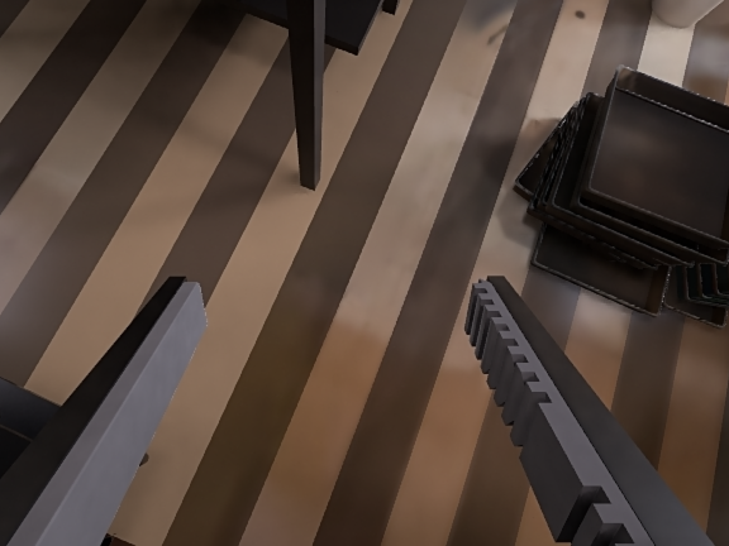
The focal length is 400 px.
What's the depth to the surface at (406, 283)? Somewhere near 100.8 cm.
What depth does the camera see the surface at (581, 339) at? I'd estimate 102.9 cm.
Quick sanity check: the surface at (138, 62) more than 200 cm out from the camera? (Y/N) N.
camera to the surface at (146, 173) distance pls 99.2 cm or so.
how far away is the surface at (579, 315) from the camera in this shot Roughly 104.3 cm from the viewpoint.
